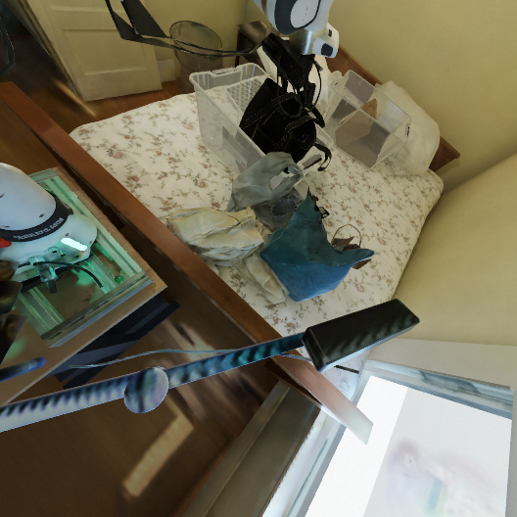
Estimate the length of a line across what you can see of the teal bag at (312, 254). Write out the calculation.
True size ≈ 27.5 cm
Edges: (283, 227), (341, 281)
Size in pixels = √((341 - 283)² + (281 - 227)²) = 79 px
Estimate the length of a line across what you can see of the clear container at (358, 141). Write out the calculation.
True size ≈ 49.4 cm
Edges: (331, 98), (397, 148)
Size in pixels = √((397 - 331)² + (148 - 98)²) = 83 px
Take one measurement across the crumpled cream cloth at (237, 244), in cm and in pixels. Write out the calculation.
True size ≈ 46.1 cm
Edges: (198, 207), (289, 293)
Size in pixels = √((289 - 198)² + (293 - 207)²) = 125 px
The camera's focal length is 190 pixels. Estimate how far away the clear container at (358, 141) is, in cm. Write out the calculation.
Depth = focal length × true size / size in pixels = 190 × 49.4 / 83 = 113.1 cm
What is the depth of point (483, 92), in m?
1.37
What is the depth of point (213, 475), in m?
1.05
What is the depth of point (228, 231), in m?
0.62
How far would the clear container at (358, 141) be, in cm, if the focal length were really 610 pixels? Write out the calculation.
Depth = focal length × true size / size in pixels = 610 × 49.4 / 83 = 363.1 cm
